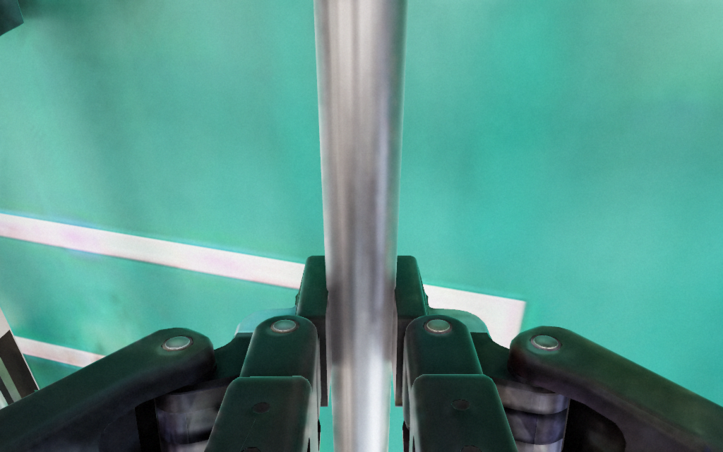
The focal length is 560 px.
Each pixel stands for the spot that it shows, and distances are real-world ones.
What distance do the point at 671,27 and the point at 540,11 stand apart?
0.113 feet

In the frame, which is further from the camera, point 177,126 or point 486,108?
point 177,126

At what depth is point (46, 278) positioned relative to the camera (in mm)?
279

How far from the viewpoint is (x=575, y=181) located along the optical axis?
0.589ft

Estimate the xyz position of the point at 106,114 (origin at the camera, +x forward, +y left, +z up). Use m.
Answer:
(0.213, 0.097, 0.043)

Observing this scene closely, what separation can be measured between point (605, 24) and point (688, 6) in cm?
2.0

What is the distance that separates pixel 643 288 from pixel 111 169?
0.685 feet

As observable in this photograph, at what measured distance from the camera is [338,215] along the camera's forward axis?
10.8 centimetres

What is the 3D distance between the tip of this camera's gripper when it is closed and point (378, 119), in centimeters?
6.4

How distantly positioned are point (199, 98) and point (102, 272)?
0.379 ft

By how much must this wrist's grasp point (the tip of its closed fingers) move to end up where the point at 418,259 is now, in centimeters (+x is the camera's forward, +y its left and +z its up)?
(6.3, -2.2, 0.4)

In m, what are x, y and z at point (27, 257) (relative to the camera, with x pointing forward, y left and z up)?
(0.274, 0.164, -0.015)

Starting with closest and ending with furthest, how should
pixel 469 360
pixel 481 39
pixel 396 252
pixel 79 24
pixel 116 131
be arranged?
pixel 469 360, pixel 396 252, pixel 481 39, pixel 79 24, pixel 116 131

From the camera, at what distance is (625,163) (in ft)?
0.564

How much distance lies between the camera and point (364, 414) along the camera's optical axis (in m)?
0.140

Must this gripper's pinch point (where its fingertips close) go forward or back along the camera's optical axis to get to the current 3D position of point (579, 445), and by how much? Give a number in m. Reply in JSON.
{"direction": "back", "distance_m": 0.046}

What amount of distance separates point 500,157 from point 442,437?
128 millimetres

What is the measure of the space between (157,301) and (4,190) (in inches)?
3.30

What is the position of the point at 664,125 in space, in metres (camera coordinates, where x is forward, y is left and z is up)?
(0.163, -0.089, 0.029)

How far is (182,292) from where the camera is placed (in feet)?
0.848

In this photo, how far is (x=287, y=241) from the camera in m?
0.225

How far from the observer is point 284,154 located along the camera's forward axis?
202mm

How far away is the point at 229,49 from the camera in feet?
0.609

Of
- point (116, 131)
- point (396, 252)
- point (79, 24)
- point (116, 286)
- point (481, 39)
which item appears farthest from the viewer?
point (116, 286)

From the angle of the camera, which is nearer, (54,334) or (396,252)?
(396,252)

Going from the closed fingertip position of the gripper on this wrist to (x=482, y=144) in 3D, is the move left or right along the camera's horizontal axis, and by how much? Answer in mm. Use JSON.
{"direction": "right", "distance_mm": 39}

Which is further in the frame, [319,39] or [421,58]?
[421,58]
